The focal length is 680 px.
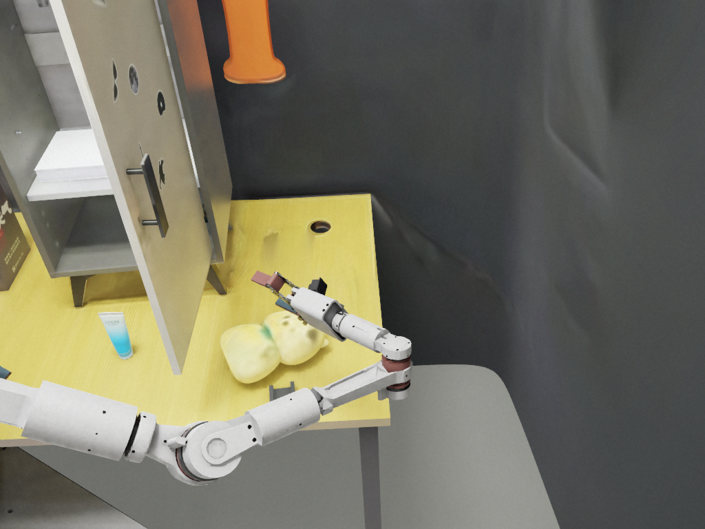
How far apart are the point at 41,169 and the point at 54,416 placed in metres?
0.833

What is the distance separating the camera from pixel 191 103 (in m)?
1.319

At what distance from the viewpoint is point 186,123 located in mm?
1327

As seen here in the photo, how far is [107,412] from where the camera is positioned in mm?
793

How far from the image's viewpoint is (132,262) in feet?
5.098

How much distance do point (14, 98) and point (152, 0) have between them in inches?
17.43

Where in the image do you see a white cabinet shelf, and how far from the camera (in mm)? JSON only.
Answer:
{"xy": [47, 189], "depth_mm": 1439}

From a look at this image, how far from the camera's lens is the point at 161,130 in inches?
47.45

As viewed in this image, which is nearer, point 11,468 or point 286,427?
point 286,427

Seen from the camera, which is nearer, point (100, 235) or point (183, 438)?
point (183, 438)

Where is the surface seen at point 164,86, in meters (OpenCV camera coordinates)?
(-0.341, -0.322, 1.228)

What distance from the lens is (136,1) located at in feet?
3.596

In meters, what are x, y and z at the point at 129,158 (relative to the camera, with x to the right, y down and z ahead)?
(-0.343, -0.164, 1.046)

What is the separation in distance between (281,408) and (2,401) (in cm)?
35.2

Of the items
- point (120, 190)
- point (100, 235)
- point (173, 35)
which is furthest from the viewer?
point (100, 235)

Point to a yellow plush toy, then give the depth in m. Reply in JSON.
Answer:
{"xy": [284, 336], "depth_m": 1.420}

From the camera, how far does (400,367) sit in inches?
41.31

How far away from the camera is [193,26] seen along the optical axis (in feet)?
4.638

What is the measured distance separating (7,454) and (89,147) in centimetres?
84.0
